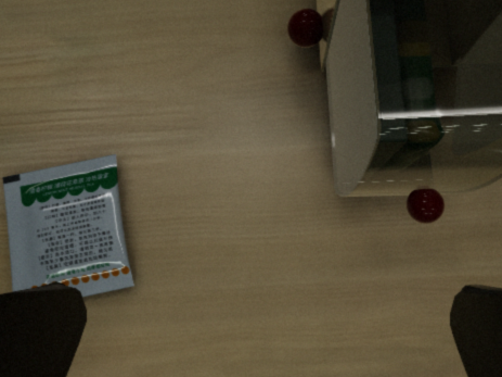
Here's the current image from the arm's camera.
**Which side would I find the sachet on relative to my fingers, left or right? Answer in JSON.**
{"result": "left"}

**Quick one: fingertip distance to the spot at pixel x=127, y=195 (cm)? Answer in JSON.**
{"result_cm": 19.1}

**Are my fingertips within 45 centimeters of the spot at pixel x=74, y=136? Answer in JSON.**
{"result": true}

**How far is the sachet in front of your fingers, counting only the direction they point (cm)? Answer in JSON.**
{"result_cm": 13.2}

